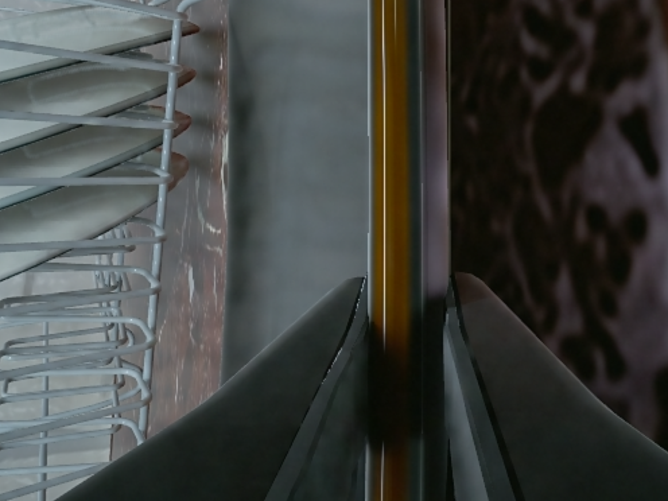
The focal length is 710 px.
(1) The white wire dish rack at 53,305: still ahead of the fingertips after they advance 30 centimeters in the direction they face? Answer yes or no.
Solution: no
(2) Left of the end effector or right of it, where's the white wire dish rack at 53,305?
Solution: left
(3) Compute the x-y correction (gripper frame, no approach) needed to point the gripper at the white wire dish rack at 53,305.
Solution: 14.7 centimeters to the left / 12.1 centimeters down
